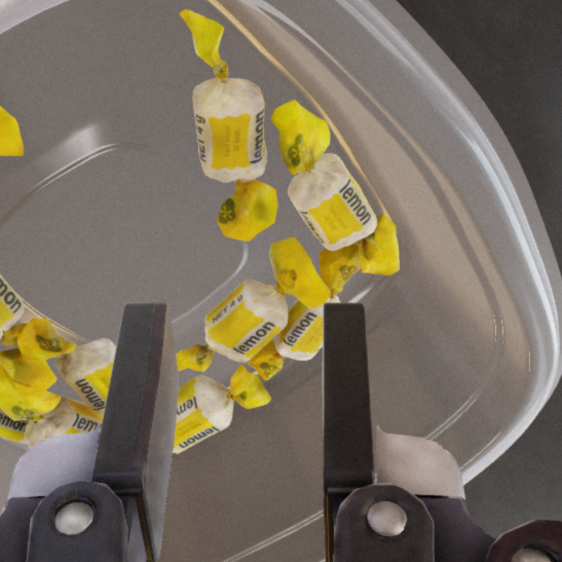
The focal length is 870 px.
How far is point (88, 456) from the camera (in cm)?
12.2
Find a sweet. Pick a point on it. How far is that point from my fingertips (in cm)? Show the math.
Where the fingertips would meet: pixel (250, 340), depth ≈ 15.1 cm
Sweet: pixel (250, 211), depth ≈ 20.7 cm
Ahead = object depth − fingertip depth = 20.7 − 15.1 = 5.6 cm
Right of the fingertips ≈ -0.3 cm
Down from the fingertips ≈ -2.7 cm
Total distance = √(ahead² + right² + down²) = √(5.6² + (-0.3)² + (-2.7)²) = 6.2 cm
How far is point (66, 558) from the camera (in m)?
0.10
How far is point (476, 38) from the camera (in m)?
0.20
